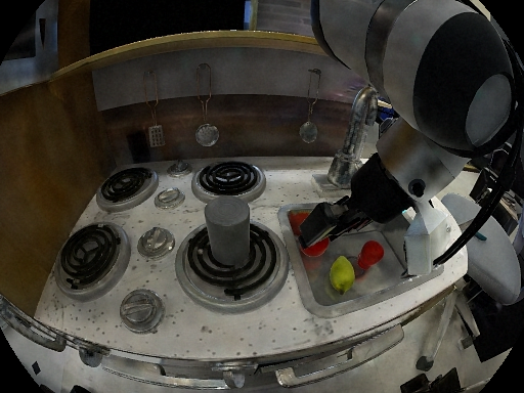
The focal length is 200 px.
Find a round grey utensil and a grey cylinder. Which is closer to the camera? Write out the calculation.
Round grey utensil: at (306, 129), depth ≈ 36.3 cm
Grey cylinder: at (230, 247), depth ≈ 18.5 cm
Comparison: 18.5 < 36.3
Closer: grey cylinder
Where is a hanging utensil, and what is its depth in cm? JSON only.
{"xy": [203, 132], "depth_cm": 34.2}
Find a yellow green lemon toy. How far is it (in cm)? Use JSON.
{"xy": [342, 284], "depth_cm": 25.0}
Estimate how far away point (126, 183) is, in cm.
32.1
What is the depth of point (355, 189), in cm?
20.5
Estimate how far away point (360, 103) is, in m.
0.261
